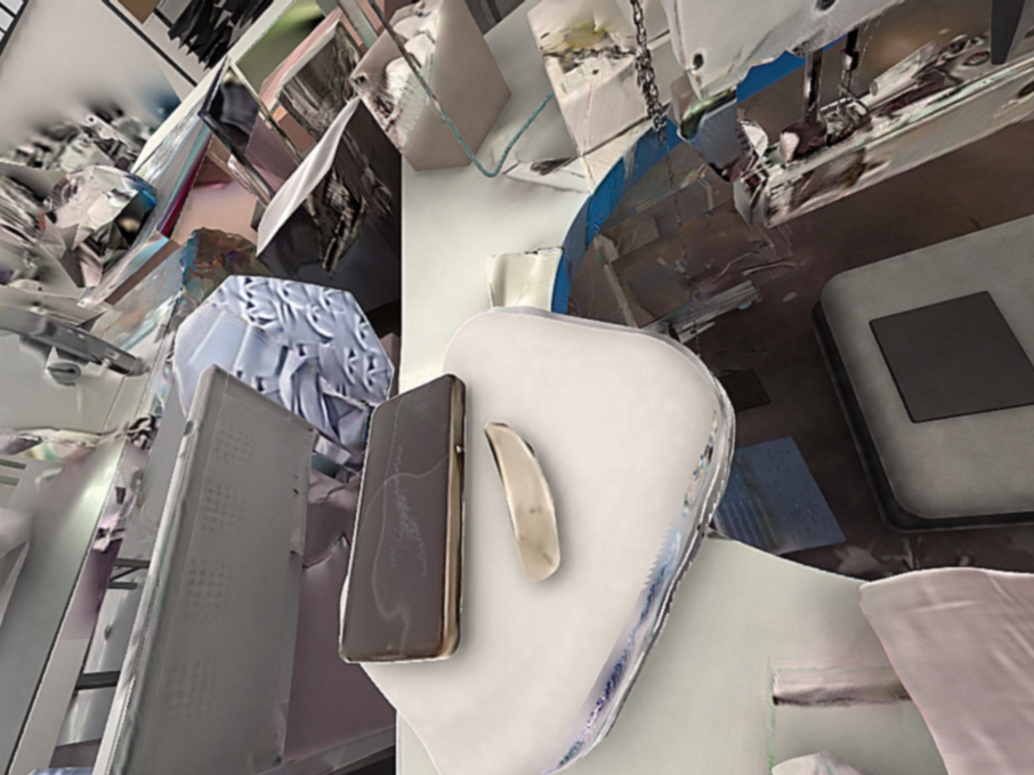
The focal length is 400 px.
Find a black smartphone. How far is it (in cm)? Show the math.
Pixel: (428, 420)
Edges: (399, 663), (407, 390)
Span in the image = sqrt((407 - 399)**2 + (663 - 390)**2) = 273 px
Real span ~ 16.2 cm
Depth = focal length * real span / span in the image = 400 * 16.2 / 273 = 23.7 cm
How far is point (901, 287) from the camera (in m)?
0.70
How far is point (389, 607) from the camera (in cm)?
21.2
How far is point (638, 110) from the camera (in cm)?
38.7
